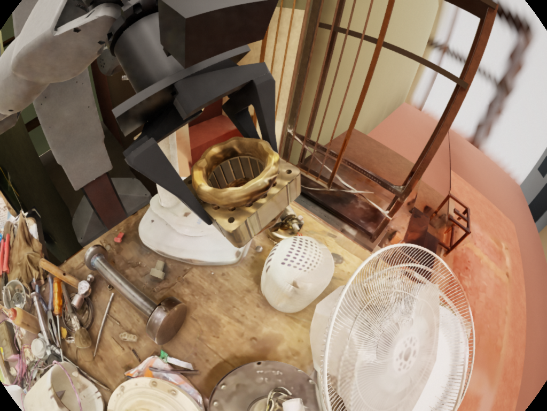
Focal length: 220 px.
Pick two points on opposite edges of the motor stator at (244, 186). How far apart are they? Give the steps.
Actual span ≈ 8.0 cm
Opposite edges: (206, 149), (278, 219)
Span in the image = sqrt((278 - 206)^2 + (219 - 149)^2) = 100 px
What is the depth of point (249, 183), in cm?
14.0
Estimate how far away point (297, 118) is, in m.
1.296
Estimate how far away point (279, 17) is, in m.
0.939
